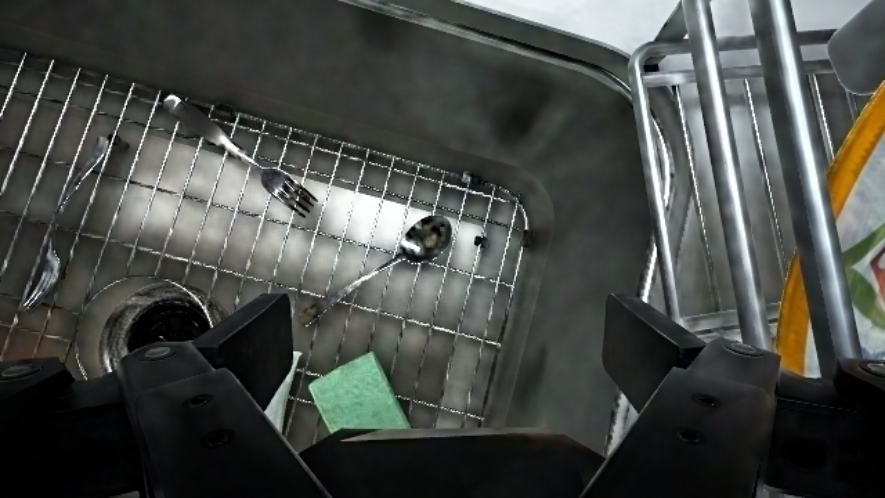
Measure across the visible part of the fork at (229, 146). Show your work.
True span: about 14.6 cm
Edge pixels: (164, 98), (282, 186)
Span in pixels = sqrt((282 - 164)^2 + (186 - 98)^2) = 147 px
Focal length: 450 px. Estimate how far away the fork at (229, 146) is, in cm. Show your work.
Depth = focal length * true span / span in pixels = 450 * 14.6 / 147 = 44.7 cm
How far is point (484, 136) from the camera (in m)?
0.399
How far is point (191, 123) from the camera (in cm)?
44.7
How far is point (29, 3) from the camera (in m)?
0.379
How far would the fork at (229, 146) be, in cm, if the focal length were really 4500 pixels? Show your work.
Depth = focal length * true span / span in pixels = 4500 * 14.6 / 147 = 446.9 cm
